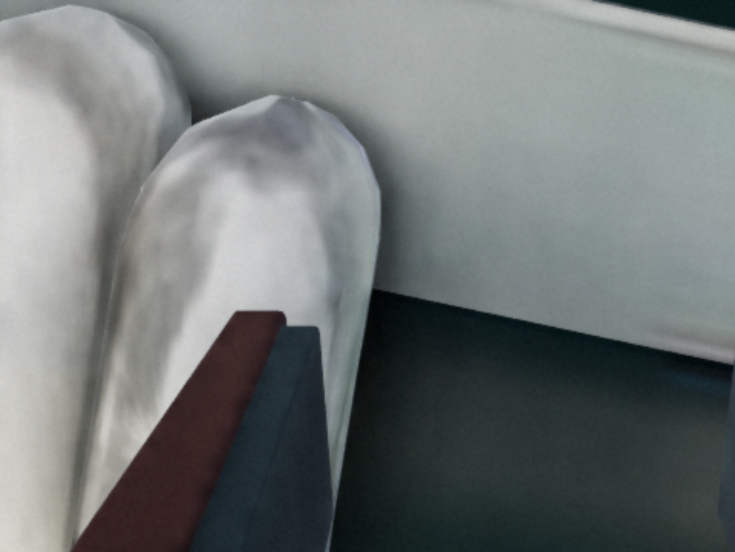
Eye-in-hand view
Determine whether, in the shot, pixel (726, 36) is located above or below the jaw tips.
above
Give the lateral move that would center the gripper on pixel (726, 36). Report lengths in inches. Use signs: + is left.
-1.3
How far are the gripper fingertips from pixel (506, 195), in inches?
3.0
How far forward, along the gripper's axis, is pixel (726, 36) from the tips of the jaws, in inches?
3.3
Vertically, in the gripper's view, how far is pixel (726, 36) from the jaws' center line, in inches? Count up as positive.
0.7
